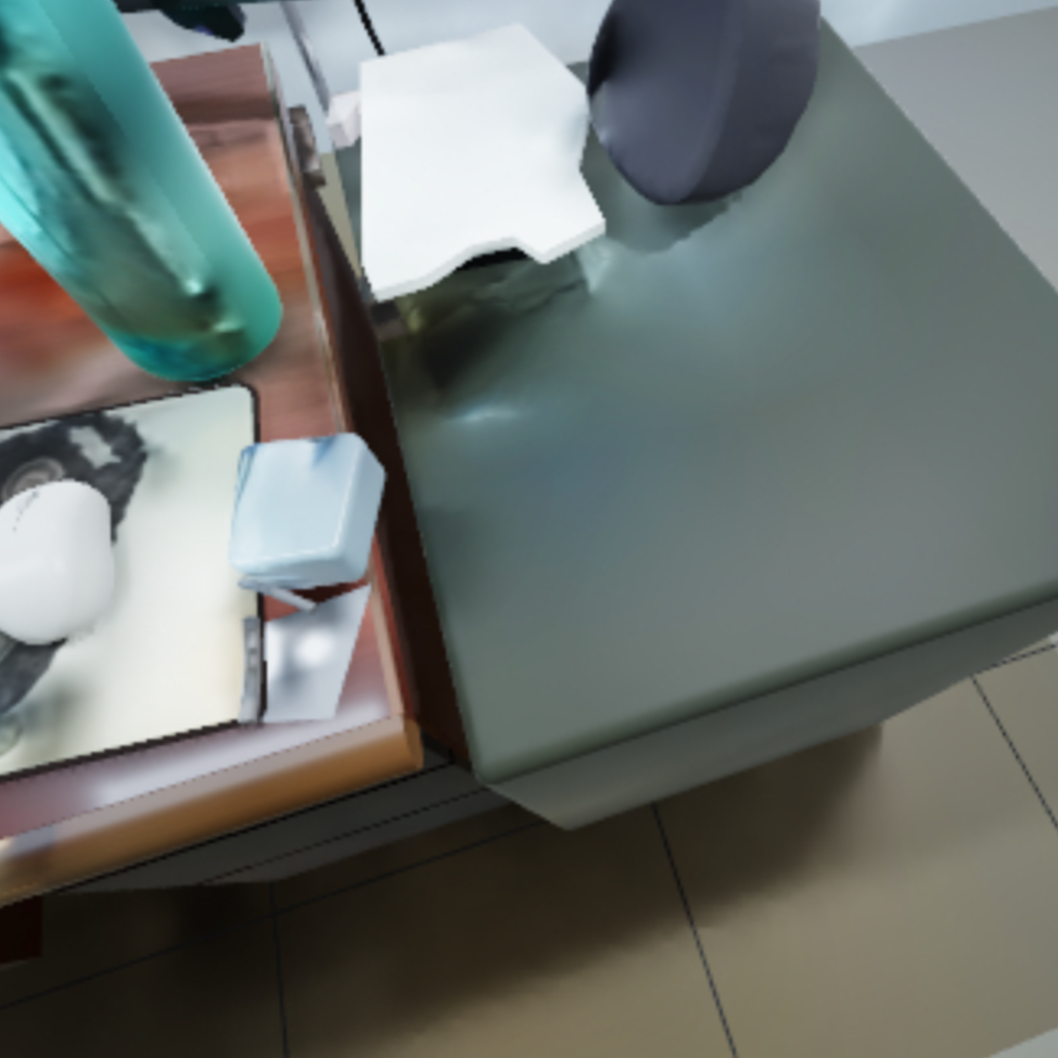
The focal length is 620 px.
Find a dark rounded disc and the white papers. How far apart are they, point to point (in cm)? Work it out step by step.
Dark rounded disc: pixel (691, 47), depth ≈ 52.1 cm
White papers: pixel (515, 177), depth ≈ 51.5 cm
Offset in the image plane ≈ 18.5 cm
Depth offset = 52.1 - 51.5 = 0.6 cm
Distance = √(offset in the image plane² + depth offset²) = √(18.5² + 0.6²) = 18.5 cm
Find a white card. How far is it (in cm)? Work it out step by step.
Pixel: (323, 639)
Edge pixels: (267, 652), (351, 655)
Apparent size = √((351 - 267)² + (655 - 652)²) = 84 px
Real size ≈ 4.8 cm
Depth = focal length × real size / apparent size = 620 × 4.8 / 84 = 35.4 cm
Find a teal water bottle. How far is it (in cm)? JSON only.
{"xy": [170, 281], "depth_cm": 36.7}
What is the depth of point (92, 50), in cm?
28.9
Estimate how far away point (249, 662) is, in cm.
34.0
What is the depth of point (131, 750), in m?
0.328
